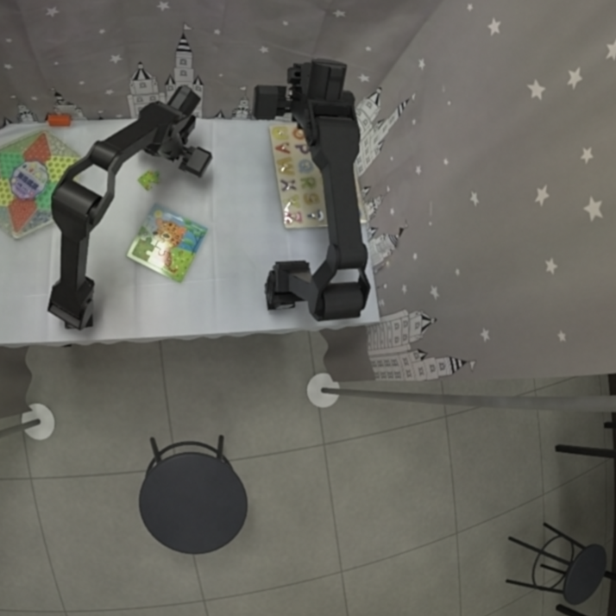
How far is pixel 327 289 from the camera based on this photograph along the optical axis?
0.65m

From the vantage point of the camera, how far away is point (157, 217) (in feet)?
3.23

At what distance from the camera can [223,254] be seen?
102.0 cm

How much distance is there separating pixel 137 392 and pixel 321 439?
75.7cm

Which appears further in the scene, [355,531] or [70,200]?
[355,531]

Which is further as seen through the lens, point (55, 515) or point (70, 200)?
point (55, 515)

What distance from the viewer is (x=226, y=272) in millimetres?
1016

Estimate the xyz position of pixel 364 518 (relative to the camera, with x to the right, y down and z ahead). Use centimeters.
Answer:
(24.3, 91.1, 177.4)

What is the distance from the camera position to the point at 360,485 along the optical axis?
179.1cm

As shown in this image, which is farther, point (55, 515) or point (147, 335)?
point (55, 515)

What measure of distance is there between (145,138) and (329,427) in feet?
4.62

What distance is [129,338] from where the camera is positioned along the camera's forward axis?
0.94 m

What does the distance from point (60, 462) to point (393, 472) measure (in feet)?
4.53

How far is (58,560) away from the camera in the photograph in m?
1.39

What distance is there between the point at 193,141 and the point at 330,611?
1.92 meters

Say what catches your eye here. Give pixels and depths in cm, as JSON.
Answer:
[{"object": "leopard picture puzzle board", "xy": [140, 248], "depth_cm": 96.2}]

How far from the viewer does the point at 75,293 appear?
29.15 inches

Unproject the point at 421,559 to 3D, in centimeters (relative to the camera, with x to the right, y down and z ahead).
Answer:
(52.9, 118.4, 181.8)
